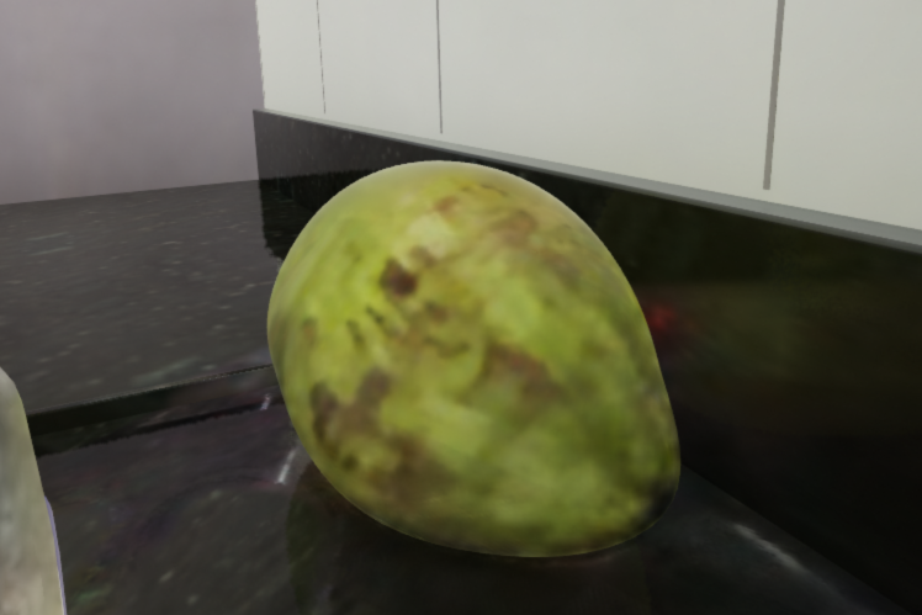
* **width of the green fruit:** 14.5 cm
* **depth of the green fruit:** 24.1 cm
